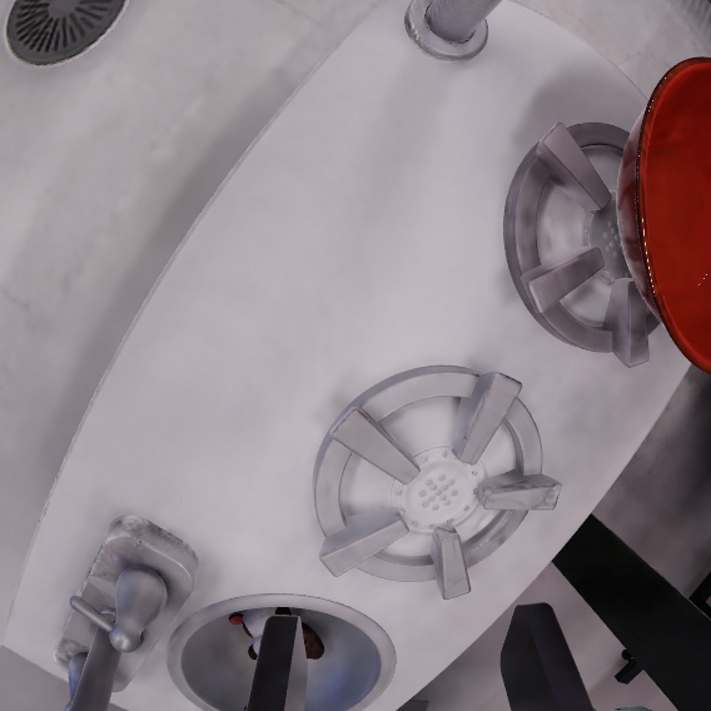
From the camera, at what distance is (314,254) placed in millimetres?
210

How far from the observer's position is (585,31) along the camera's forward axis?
0.611 meters

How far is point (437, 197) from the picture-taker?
0.697 feet

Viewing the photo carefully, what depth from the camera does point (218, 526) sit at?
23.3 centimetres

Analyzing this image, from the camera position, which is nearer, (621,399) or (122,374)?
(122,374)

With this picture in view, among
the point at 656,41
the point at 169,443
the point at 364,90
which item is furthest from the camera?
the point at 656,41

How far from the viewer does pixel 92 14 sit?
1.604 feet

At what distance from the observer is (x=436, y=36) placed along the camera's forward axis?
7.34 inches

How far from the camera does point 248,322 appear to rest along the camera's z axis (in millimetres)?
212

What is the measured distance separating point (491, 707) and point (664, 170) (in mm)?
1302

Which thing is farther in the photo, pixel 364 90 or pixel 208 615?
pixel 208 615

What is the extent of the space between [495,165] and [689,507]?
3.707 feet

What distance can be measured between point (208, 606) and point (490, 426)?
200 millimetres

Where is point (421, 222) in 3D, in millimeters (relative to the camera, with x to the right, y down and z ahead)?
(32, -65, 214)

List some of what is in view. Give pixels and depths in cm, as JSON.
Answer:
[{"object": "red bowl", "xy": [681, 215], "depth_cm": 20.6}, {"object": "toy tap knob", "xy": [143, 583], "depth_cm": 19.9}]

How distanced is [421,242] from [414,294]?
2.6 cm

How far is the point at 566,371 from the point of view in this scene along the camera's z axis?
0.803 feet

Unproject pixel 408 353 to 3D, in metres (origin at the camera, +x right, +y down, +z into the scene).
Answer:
(0.027, -0.001, 0.228)
